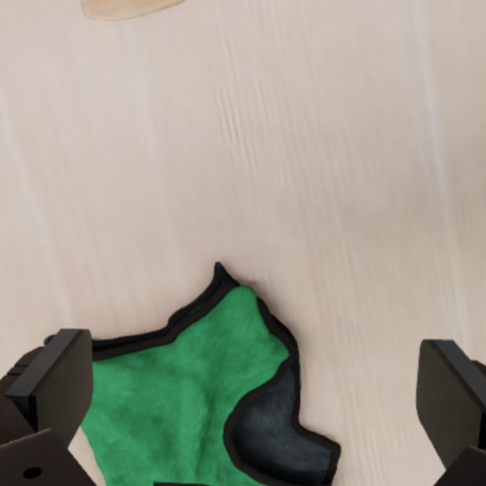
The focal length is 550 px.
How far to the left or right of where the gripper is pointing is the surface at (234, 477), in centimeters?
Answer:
Left 1.0 cm
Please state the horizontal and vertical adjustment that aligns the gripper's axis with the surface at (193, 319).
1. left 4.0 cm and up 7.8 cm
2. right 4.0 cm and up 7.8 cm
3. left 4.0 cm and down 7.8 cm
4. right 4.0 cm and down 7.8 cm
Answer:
3.
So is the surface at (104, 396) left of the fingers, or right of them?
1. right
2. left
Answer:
2.
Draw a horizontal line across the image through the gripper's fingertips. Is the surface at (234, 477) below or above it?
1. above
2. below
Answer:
2.
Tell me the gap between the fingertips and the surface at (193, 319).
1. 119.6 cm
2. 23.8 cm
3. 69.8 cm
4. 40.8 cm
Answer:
2.
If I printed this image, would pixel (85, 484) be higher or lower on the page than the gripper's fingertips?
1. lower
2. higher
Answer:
1.
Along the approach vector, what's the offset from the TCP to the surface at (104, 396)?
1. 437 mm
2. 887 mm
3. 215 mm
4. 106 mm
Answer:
3.
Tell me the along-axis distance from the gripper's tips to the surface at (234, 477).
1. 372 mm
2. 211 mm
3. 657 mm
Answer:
2.
